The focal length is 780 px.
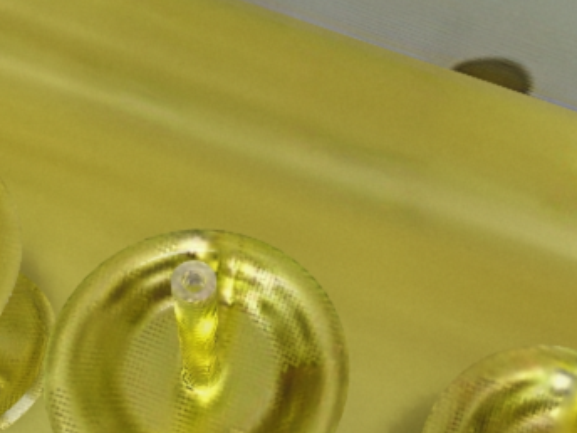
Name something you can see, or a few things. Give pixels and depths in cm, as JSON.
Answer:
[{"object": "gold candle holder", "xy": [187, 356], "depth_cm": 17.3}]

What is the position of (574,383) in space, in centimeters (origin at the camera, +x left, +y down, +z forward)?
(-7.5, 4.4, 19.6)

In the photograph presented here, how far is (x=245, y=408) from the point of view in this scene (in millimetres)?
192

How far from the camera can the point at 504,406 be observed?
0.640ft

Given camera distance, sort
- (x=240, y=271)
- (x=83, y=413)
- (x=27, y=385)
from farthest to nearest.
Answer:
(x=27, y=385)
(x=240, y=271)
(x=83, y=413)

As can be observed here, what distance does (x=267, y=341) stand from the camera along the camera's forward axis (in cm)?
20.0

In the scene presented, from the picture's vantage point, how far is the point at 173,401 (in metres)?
0.191

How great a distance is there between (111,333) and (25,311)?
0.258ft

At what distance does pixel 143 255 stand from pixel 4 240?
0.034 metres

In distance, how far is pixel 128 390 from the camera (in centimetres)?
19.2

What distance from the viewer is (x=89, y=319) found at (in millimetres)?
192

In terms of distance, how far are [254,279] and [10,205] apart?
2.54 inches

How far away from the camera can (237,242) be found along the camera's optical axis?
20.4 cm

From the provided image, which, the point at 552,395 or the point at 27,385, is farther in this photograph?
the point at 27,385

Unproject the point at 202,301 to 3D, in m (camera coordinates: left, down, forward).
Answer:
(0.016, 0.015, 0.142)

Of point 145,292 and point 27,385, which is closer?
point 145,292

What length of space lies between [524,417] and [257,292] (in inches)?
3.04

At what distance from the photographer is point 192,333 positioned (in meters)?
0.157
